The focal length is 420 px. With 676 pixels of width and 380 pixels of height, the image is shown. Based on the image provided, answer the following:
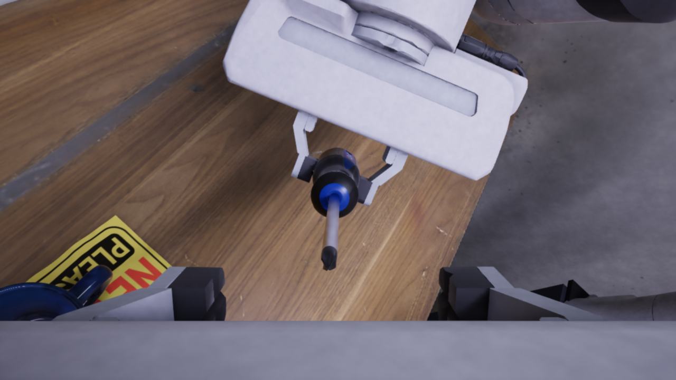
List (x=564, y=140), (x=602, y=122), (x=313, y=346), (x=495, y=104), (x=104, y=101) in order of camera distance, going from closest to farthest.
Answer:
(x=313, y=346) < (x=495, y=104) < (x=104, y=101) < (x=602, y=122) < (x=564, y=140)

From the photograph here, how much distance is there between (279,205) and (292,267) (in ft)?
0.27

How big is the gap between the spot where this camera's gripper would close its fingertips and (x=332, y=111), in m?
0.18

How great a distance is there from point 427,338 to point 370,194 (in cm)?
24.2

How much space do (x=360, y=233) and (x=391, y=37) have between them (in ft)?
1.18

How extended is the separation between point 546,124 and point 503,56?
86.3cm

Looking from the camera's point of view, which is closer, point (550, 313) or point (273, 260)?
point (550, 313)

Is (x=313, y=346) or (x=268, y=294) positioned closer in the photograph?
(x=313, y=346)

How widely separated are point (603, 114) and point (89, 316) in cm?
112.3

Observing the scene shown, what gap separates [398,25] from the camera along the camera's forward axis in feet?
0.87

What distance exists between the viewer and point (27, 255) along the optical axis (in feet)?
1.30

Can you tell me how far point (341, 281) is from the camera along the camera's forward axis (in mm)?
545

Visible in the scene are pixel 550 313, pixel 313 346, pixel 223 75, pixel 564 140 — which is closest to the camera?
pixel 313 346

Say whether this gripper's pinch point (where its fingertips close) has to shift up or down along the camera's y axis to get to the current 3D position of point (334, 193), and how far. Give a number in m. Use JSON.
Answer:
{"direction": "up", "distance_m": 0.027}

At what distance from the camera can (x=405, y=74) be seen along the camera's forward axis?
28.5cm

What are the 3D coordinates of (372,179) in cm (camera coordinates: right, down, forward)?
(2.5, -0.8, 30.9)

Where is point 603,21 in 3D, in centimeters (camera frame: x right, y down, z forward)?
(53.9, -34.1, 85.3)

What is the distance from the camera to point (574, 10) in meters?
0.27

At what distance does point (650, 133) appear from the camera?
3.113ft

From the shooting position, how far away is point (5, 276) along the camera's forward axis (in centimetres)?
38.3

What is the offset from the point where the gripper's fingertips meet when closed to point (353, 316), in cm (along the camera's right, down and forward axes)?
(2.2, 13.1, 41.0)

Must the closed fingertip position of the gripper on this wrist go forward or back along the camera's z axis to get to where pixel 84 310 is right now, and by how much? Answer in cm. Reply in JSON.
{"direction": "back", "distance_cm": 3.4}

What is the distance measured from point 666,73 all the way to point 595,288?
0.73 metres

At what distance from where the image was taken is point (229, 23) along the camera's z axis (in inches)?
24.40

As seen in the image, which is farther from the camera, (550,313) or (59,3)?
(59,3)

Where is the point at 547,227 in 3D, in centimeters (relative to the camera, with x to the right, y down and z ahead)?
(62.7, 11.3, 125.9)

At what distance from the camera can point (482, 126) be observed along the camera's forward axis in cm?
28.9
